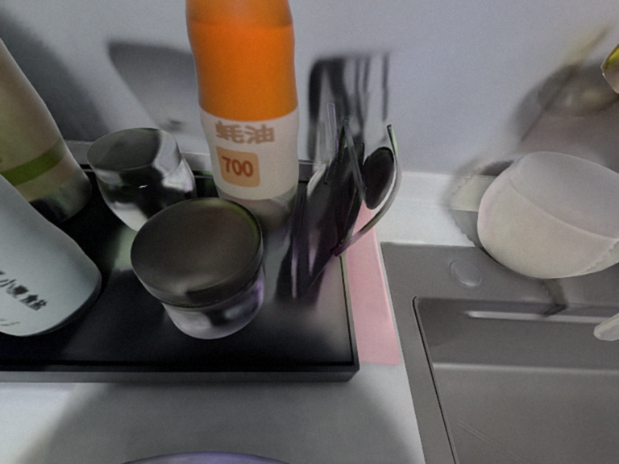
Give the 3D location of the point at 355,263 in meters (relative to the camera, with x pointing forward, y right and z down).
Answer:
(0.271, 0.049, 0.033)

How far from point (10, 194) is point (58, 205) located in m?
0.122

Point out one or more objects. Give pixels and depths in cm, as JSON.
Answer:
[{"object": "white plastic container", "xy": [559, 218], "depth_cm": 21.7}, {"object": "jar", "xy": [189, 241], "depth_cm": 15.4}]

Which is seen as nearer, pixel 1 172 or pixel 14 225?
pixel 14 225

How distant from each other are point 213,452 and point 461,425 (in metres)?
0.416

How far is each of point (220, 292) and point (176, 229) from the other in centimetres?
5.2

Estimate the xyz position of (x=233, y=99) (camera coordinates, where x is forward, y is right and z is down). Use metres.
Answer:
(0.162, -0.049, -0.085)

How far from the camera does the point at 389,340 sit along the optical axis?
0.219m

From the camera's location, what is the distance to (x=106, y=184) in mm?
205

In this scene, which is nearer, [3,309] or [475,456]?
[3,309]

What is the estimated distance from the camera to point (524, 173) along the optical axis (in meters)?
0.242

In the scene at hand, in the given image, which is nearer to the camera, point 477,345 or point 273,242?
point 273,242

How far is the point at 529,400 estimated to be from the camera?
0.388 m

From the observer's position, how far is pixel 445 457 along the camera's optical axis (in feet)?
0.569

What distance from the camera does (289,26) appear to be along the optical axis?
154mm

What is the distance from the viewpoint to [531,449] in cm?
34.9

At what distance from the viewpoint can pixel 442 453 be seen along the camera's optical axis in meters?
0.174

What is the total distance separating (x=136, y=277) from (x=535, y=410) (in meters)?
0.561
